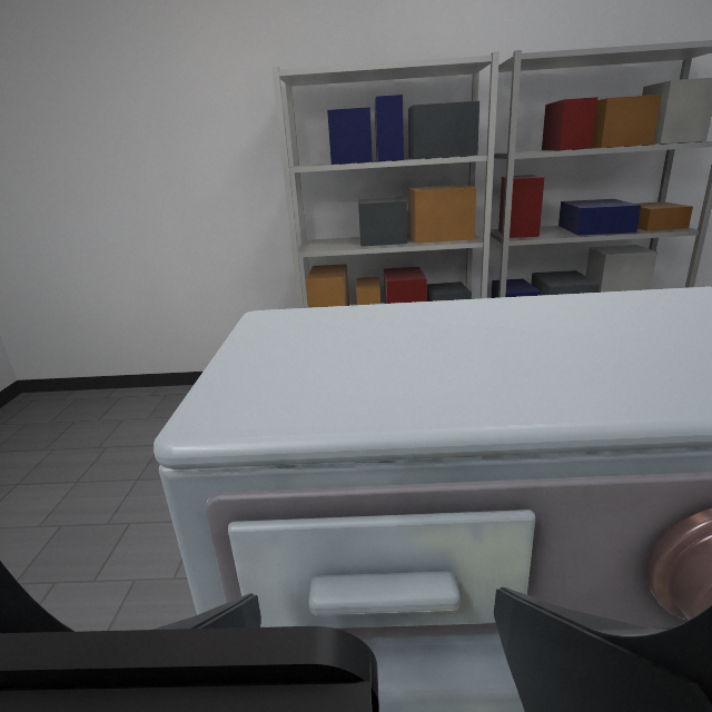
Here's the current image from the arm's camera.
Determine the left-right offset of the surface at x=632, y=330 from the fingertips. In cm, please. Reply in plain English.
For the surface at x=632, y=330: 11.8 centimeters right.
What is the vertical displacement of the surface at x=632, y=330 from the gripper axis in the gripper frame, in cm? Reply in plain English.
Move 5.2 centimeters up.
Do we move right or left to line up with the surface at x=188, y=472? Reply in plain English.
It's left for the surface at x=188, y=472.
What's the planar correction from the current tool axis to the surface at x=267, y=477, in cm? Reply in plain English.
Aligning the claw with the surface at x=267, y=477 in gripper coordinates takes 3.5 centimeters left and 2.9 centimeters up.
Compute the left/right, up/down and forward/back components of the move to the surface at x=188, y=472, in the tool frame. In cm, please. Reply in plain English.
Go 6.1 centimeters left, 3.1 centimeters up and 2.4 centimeters forward.
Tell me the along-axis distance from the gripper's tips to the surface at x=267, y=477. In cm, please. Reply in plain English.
Still 2.3 centimeters.
